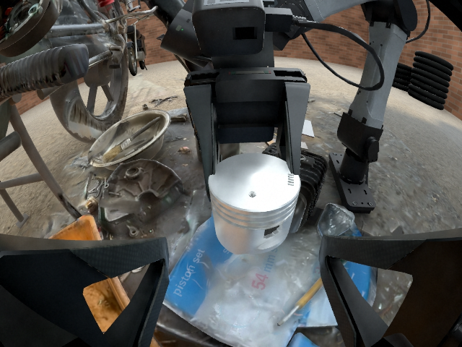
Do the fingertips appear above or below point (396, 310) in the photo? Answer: above
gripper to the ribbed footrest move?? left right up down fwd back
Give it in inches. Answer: 5.4 left, then 4.5 up, then 0.3 forward
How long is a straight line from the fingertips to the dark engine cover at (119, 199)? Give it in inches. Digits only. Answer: 14.2
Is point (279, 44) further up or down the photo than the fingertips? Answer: up
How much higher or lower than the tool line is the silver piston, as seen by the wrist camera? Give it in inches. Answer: 0.4 up
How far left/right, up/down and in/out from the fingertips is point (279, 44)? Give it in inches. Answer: 1.8 right, then 6.4 up, then 4.4 forward
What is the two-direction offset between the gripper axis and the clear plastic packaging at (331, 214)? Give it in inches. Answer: 6.5 right, then 2.4 down
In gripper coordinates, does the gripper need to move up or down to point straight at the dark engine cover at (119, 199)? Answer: down
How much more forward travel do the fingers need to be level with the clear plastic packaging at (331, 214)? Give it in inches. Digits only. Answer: 8.2
